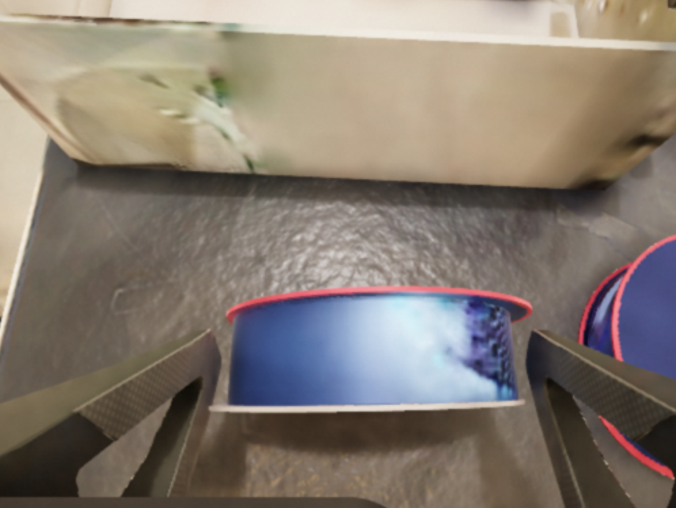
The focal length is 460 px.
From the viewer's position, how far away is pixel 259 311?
12.5 cm

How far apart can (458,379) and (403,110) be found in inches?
3.99

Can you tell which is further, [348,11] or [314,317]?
[348,11]

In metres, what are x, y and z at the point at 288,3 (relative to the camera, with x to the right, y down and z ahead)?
(-0.026, -0.136, 0.252)

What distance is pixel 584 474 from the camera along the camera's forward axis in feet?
0.342

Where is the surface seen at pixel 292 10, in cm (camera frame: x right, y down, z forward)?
(-2.4, -13.2, 25.1)

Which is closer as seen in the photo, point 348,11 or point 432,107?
point 432,107

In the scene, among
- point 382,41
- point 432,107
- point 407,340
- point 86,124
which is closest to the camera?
point 407,340

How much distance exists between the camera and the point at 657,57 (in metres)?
0.133

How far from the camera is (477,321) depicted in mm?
118

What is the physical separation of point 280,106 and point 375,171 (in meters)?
0.061

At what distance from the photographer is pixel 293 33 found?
0.447 ft

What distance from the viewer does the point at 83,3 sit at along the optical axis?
0.228 metres

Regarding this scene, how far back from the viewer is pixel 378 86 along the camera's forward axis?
0.156 m

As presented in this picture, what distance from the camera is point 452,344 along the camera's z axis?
112 mm

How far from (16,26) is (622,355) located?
0.751ft

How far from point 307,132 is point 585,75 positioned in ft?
0.335
